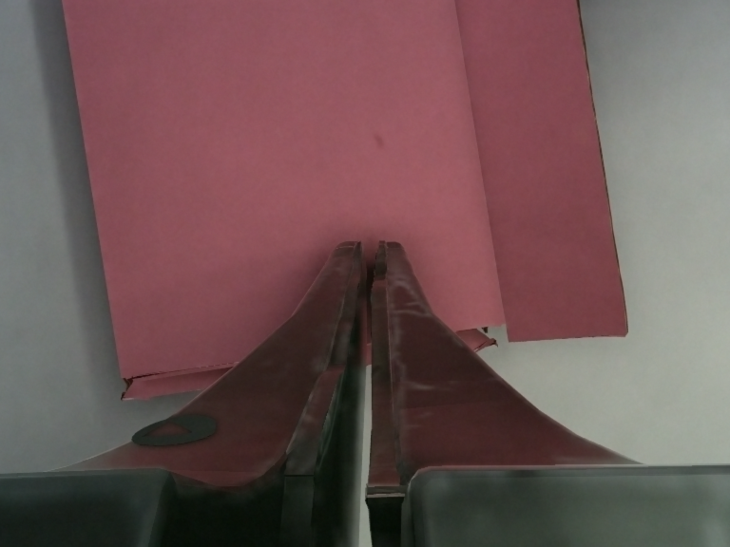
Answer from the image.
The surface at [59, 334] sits 184 mm from the camera.
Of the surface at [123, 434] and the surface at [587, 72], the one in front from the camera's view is the surface at [587, 72].
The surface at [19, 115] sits 184 mm from the camera.
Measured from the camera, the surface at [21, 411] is 184 mm away.
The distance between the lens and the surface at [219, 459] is 61 mm.
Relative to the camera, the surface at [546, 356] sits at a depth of 182 mm.
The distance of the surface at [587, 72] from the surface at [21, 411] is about 150 mm.
